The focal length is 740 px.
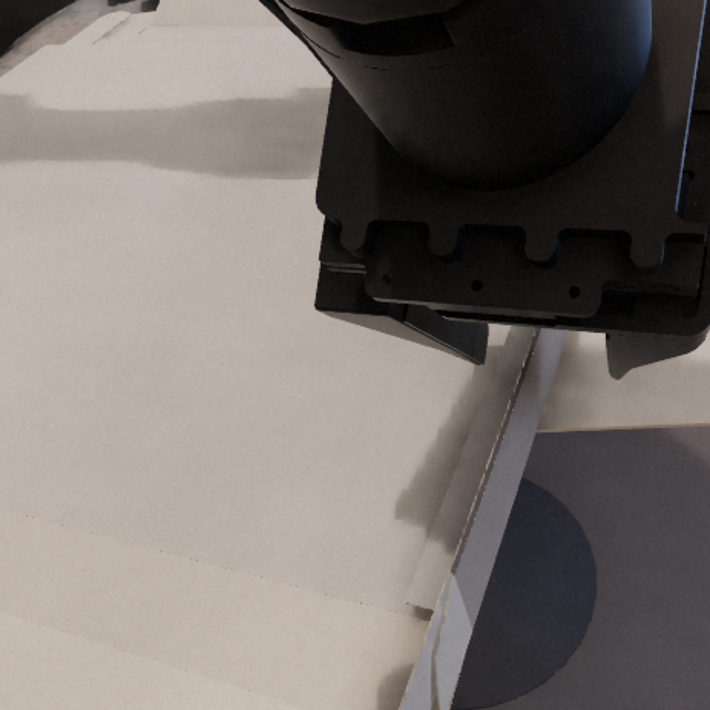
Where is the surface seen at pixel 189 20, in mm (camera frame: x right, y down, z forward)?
(-114, -233, 566)

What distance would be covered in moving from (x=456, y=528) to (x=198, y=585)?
80mm

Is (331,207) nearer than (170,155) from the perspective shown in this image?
Yes

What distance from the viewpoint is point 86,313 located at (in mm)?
333

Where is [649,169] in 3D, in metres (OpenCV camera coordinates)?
(0.055, -0.034, 0.137)

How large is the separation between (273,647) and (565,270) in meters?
0.132

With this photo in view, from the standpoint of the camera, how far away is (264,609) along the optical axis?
8.32 inches

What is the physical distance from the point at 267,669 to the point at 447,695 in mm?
53

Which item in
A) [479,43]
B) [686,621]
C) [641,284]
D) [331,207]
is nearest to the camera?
[479,43]

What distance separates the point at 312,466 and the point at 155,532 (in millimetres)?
54

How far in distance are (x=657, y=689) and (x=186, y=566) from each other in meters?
0.873

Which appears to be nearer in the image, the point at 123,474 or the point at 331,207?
the point at 331,207

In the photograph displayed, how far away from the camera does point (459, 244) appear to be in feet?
0.499

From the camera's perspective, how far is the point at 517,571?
3.350 feet

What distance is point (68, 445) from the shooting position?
276mm

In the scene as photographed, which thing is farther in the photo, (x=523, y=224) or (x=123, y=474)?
(x=123, y=474)

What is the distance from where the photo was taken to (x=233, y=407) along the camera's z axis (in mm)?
273

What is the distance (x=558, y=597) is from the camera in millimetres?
988

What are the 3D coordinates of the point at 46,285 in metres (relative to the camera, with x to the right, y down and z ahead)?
(-0.138, -0.029, 0.355)

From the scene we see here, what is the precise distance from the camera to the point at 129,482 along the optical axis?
0.257 m

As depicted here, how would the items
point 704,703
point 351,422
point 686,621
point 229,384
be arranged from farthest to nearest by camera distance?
point 686,621, point 704,703, point 229,384, point 351,422

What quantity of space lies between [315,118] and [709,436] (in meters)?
0.979

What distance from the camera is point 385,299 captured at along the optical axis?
0.161 m
